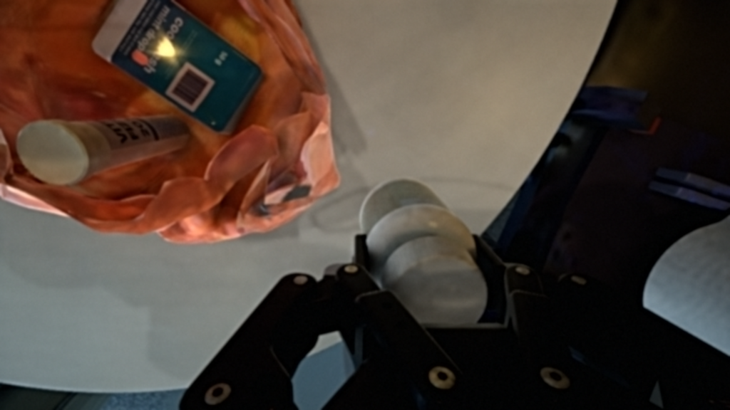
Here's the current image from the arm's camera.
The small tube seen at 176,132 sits 241 millimetres from the camera.
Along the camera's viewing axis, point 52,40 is 208 millimetres out.
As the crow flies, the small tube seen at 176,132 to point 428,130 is 204 millimetres.
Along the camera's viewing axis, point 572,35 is 263 millimetres out.
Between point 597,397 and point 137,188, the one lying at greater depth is point 137,188.
